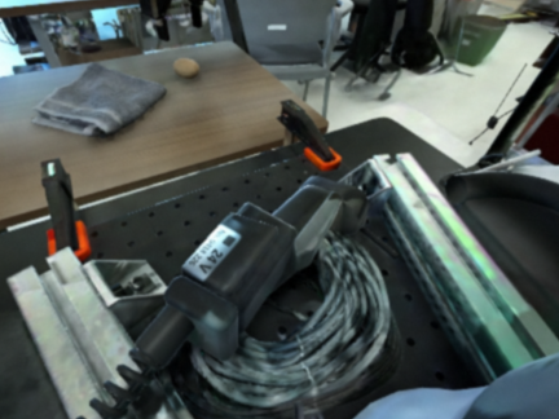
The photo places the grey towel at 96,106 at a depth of 0.506 m.
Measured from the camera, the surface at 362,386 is 0.193 m away.
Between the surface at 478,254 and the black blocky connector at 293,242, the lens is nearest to the black blocky connector at 293,242.
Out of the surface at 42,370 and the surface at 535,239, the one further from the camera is the surface at 535,239.
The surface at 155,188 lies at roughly 0.323 m from the camera.
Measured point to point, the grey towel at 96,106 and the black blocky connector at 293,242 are 0.487 m apart.
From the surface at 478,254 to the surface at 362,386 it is 0.126 m.
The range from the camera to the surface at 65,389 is 0.149 m.
